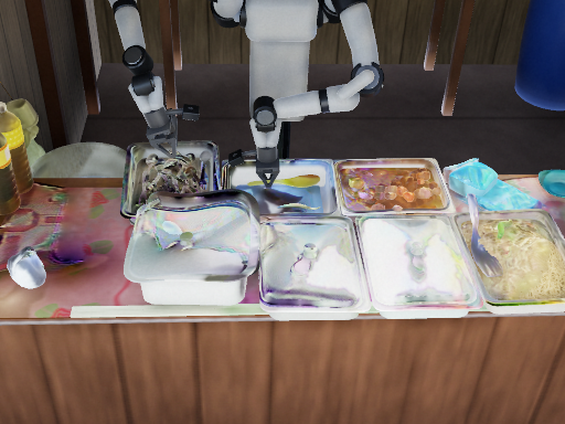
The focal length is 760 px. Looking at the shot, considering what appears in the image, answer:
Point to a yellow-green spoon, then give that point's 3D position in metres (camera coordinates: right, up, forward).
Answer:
(300,181), at (0.053, 0.088, 2.225)

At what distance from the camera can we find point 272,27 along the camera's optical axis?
209.7 centimetres

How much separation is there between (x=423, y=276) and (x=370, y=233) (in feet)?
0.66

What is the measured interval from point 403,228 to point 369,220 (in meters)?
0.09

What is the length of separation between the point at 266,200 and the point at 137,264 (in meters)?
0.53

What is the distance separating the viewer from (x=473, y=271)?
6.208 feet

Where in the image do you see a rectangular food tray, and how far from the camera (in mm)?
(347, 315), 1807 mm

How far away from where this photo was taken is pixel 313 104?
2.01 m

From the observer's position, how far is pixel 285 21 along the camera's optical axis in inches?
82.23

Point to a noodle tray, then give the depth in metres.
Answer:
(499, 309), 1.837 metres

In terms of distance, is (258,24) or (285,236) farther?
(258,24)

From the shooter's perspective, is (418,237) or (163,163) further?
(163,163)

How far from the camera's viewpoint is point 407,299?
180.0 cm

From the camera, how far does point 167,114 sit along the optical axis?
195.0cm

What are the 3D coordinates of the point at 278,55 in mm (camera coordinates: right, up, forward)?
(-11, 447, 2187)

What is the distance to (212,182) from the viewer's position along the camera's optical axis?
221.8 centimetres

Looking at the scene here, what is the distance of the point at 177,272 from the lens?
1.77m

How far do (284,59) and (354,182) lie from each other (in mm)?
409

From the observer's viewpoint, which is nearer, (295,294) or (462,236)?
(295,294)

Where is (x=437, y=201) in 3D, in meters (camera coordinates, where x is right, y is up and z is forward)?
(0.439, 0.030, 2.160)
